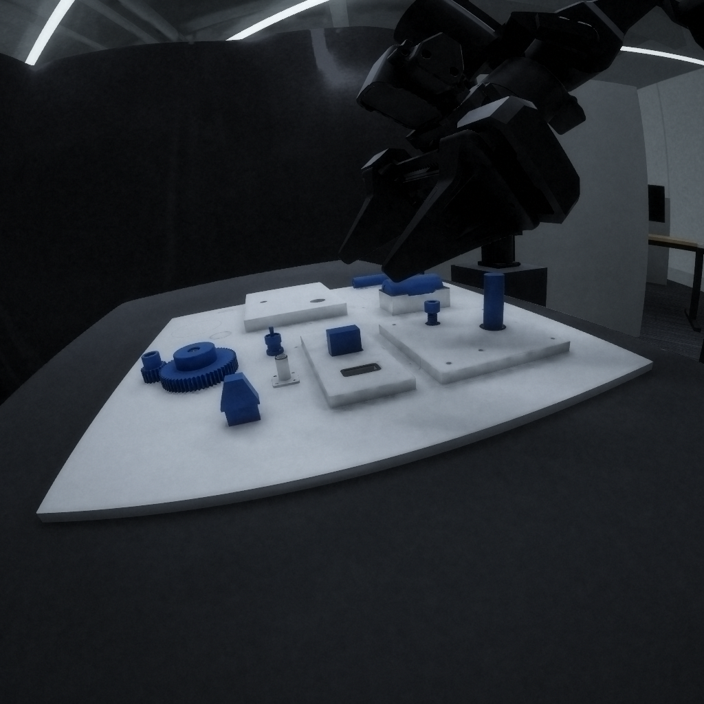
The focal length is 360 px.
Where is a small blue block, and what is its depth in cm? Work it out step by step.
Location: (240, 409)
Endpoints: (220, 402), (258, 394)
Span in pixels = √((258 - 220)² + (402 - 394)²) = 39 px
True span ≈ 2.1 cm
Depth = focal length · true span / span in pixels = 360 · 2.1 / 39 = 19.4 cm
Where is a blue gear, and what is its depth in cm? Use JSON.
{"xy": [148, 368], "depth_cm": 24.7}
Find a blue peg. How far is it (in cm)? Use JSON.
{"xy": [491, 298], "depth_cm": 25.2}
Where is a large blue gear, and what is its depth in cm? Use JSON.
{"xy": [201, 375], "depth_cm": 23.0}
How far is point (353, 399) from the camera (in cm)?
19.3
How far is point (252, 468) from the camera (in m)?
0.149
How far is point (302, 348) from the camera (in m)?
0.287
